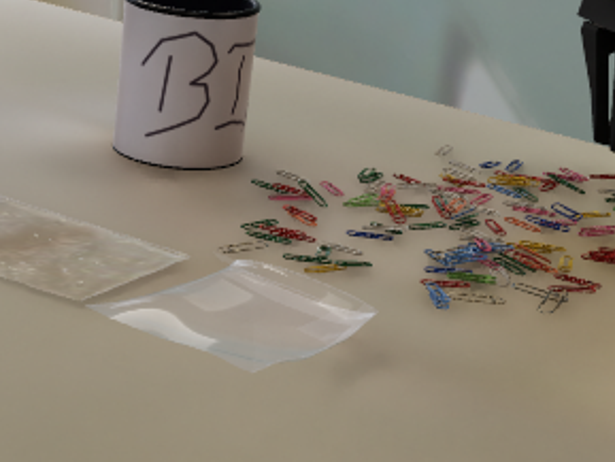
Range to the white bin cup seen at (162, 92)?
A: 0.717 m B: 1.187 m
B
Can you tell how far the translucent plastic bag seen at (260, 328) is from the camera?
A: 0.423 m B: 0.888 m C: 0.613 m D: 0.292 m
B
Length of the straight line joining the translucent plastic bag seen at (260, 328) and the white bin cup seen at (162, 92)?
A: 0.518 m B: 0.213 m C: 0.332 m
C
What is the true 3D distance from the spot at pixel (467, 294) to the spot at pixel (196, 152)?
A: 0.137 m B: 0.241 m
B
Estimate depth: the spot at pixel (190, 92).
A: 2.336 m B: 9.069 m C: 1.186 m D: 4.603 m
C
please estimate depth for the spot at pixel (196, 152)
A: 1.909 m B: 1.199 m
B
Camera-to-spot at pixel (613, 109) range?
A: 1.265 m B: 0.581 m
A
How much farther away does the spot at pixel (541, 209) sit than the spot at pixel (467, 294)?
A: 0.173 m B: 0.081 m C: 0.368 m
A
